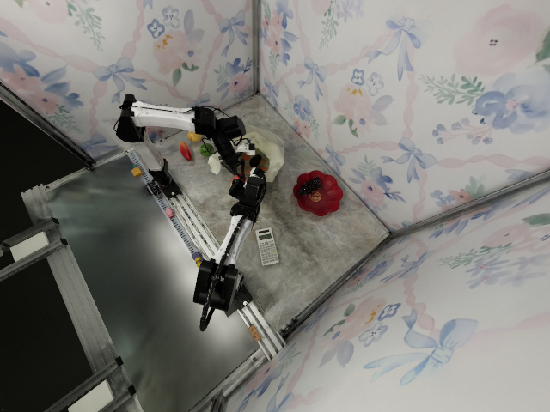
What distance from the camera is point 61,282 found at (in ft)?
2.770

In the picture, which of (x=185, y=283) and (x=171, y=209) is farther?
(x=171, y=209)

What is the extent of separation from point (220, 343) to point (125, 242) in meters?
0.595

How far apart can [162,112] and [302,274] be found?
81.7cm

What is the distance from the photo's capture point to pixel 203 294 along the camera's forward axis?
499 mm

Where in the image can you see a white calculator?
(271,255)

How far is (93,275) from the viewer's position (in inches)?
33.70

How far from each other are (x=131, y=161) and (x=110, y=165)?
0.097 m

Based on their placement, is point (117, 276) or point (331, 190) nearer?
point (117, 276)

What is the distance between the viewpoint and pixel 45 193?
0.968 meters

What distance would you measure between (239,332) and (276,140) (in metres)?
0.888

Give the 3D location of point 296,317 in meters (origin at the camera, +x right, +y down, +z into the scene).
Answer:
(0.092, 0.487, 0.904)

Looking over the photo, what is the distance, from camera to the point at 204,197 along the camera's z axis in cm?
102.9

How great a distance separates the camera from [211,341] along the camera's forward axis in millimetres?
806

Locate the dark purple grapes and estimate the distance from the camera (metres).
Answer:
(307, 189), 0.994 metres

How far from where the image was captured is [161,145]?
3.686 ft

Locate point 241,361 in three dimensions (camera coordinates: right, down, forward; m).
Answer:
(-0.130, 0.596, 0.789)

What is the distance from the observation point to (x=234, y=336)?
81.9 cm

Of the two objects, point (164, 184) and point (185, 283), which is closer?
point (185, 283)
